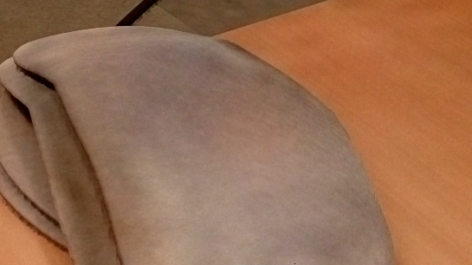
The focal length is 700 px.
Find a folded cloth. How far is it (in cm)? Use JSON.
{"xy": [197, 209], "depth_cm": 15.0}
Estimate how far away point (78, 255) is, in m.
0.150
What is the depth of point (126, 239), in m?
0.147
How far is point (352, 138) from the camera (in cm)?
20.4
